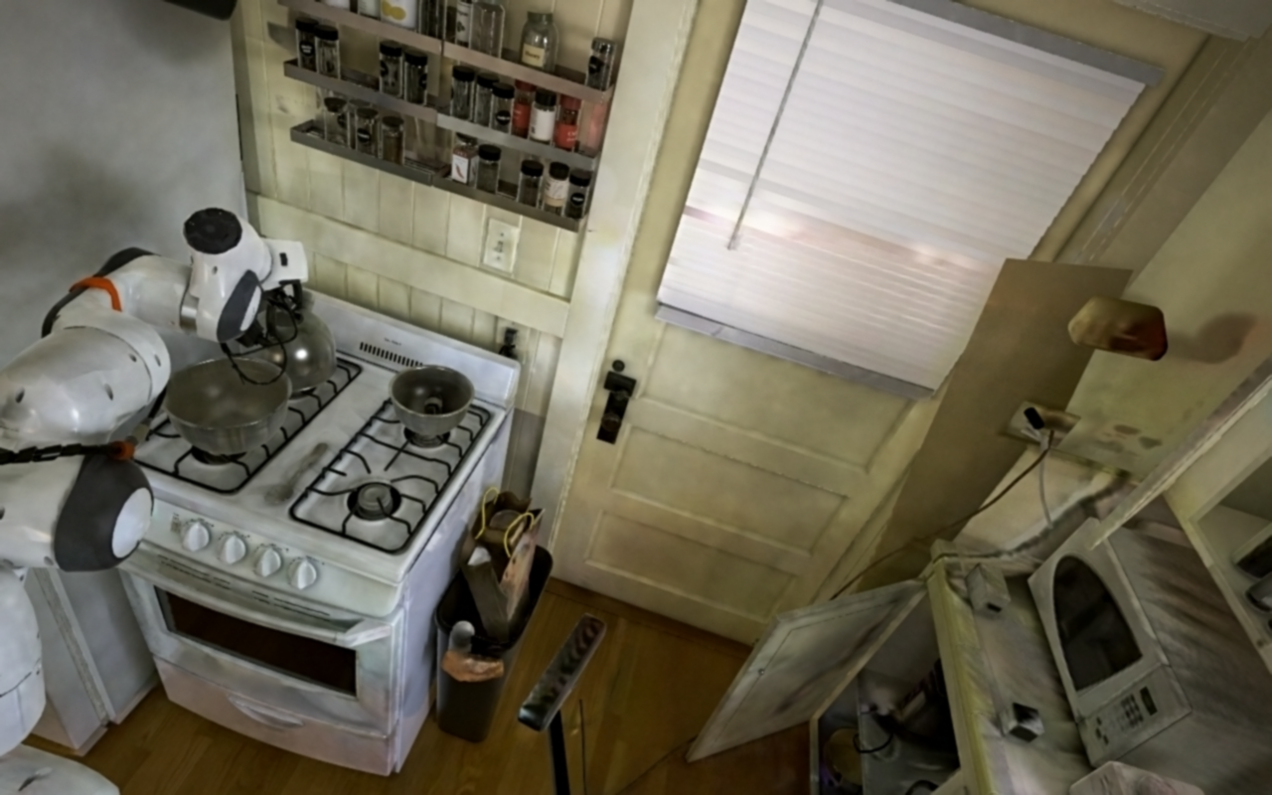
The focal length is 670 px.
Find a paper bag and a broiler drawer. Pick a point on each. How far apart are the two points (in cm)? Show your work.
Paper bag: pixel (500, 555), depth ≈ 155.9 cm
Broiler drawer: pixel (220, 699), depth ≈ 160.4 cm
Offset across the image ≈ 77.1 cm
Depth offset = 160.4 - 155.9 = 4.5 cm
Straight-line distance = sqrt(offset across the image^2 + depth offset^2) = sqrt(77.1^2 + 4.5^2) = 77.2 cm
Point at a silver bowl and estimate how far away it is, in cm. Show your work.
Location: (408, 405)
Edge pixels: (392, 399), (472, 399)
Size in the image = 472 - 392 = 80 px
Real size ≈ 16.1 cm
Depth = focal length * real size / size in the image = 670 * 16.1 / 80 = 134.8 cm
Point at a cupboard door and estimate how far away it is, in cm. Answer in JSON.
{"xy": [791, 644], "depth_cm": 163.3}
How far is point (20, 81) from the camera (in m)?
0.95
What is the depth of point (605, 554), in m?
2.24
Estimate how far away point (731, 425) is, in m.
1.81
